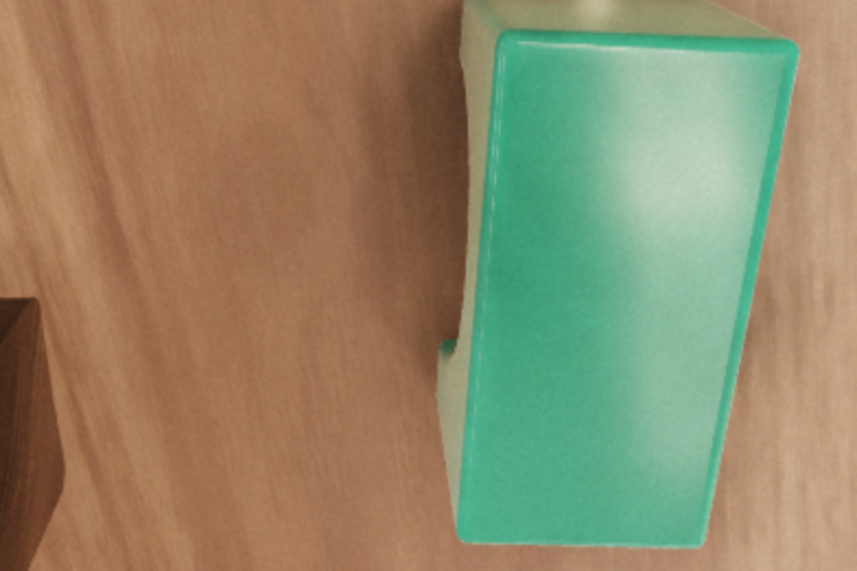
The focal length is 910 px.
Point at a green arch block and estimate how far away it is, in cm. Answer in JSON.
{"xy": [611, 92], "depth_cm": 8.7}
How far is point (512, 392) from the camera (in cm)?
9.7
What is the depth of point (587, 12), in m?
0.096
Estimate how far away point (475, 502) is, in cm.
10.2
